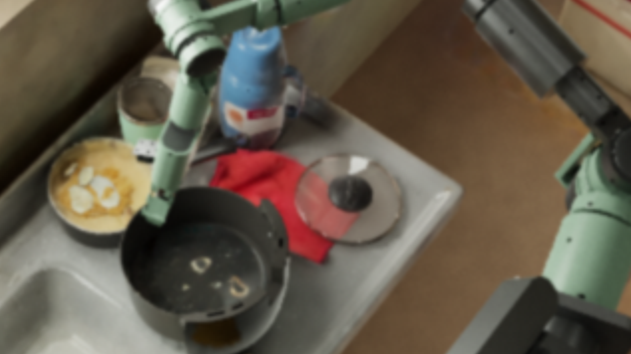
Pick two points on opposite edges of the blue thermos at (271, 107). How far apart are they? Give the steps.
True size ≈ 13.1 cm
Edges: (219, 107), (300, 107)
Size in the image = 300 − 219 = 81 px
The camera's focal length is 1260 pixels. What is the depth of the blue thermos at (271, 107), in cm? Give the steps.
Depth = focal length × true size ÷ size in the image = 1260 × 13.1 ÷ 81 = 203.8 cm
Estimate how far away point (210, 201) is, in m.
1.929
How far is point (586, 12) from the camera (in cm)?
313.3
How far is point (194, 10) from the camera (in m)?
1.477
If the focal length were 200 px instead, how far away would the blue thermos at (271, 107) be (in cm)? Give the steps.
Depth = focal length × true size ÷ size in the image = 200 × 13.1 ÷ 81 = 32.3 cm
